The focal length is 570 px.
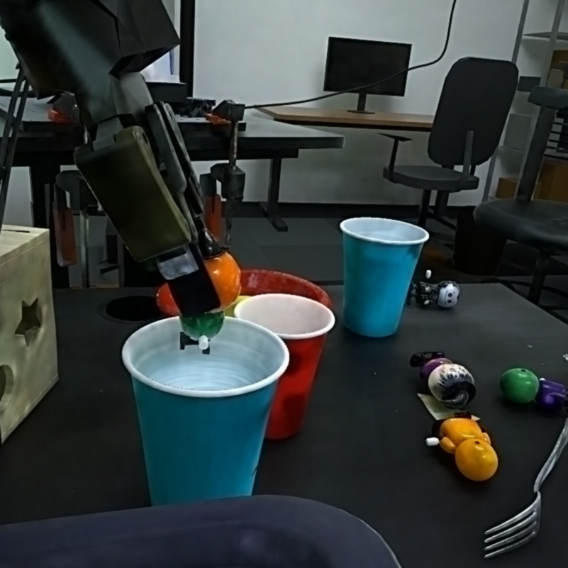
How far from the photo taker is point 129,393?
0.494m

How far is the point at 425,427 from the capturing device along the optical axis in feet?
1.595

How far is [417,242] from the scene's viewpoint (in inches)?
23.17

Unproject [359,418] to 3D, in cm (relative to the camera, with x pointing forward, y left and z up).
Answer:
(48.9, -6.4, -11.4)

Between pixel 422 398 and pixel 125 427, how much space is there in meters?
0.265

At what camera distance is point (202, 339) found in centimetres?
30.2

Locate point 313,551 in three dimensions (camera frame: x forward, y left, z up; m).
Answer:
(0.155, -0.008, -0.072)

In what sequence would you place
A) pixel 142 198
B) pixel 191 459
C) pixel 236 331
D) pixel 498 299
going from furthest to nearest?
1. pixel 498 299
2. pixel 236 331
3. pixel 191 459
4. pixel 142 198

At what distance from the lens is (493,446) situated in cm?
47.0

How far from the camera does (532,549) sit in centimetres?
37.0

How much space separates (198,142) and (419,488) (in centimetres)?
50.4

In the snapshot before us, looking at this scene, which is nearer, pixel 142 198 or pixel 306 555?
pixel 306 555

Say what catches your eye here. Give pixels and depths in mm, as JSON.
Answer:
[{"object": "silver fork", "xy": [559, 444], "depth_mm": 457}, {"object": "orange toy", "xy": [479, 468], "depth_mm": 413}, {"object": "blue cup", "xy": [371, 272], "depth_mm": 602}]

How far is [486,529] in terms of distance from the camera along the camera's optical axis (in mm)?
383

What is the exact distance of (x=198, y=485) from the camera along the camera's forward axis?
1.062ft

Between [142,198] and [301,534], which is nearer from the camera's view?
[301,534]

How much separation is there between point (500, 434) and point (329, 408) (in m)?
0.144

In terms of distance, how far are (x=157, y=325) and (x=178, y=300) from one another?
0.073 metres
